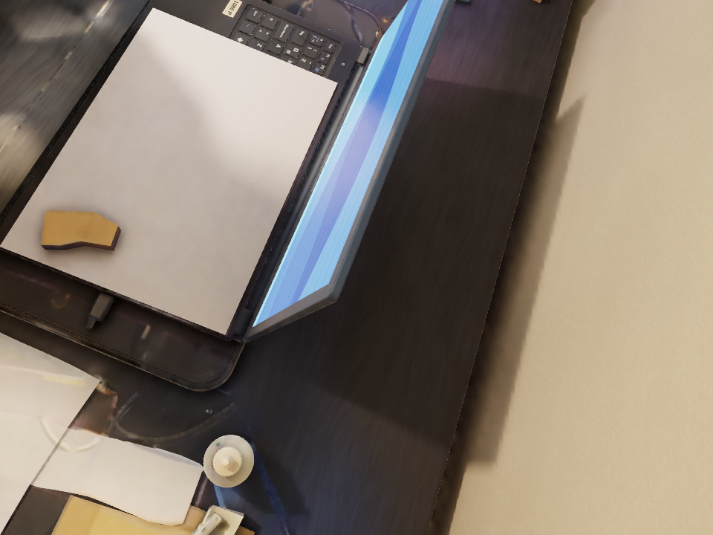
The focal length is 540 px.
<question>Compare point (650, 368) with the black laptop at pixel (340, 145): which one is closer to the camera? Tell me briefly.</question>
<answer>Pretty sure it's point (650, 368).</answer>
<question>Compare point (277, 122) with point (509, 465): which one is closer to the camera? Tell me briefly.</question>
<answer>Pretty sure it's point (509, 465).</answer>
<question>Compare the white paper sheet at pixel (191, 172) with point (451, 65): which one is closer to the camera? Tell me briefly.</question>
<answer>Pretty sure it's the white paper sheet at pixel (191, 172).</answer>
<question>How much distance separates the camera from point (466, 373)? Tell me briefly.</question>
<answer>548 millimetres.</answer>
<question>Looking at this photo, what's the depth of point (69, 27)? Tell me briefly.</question>
<answer>The depth is 591 millimetres.</answer>
<question>i need the depth for point (242, 192)
Tell me briefly.</question>
<answer>527 millimetres or so.</answer>
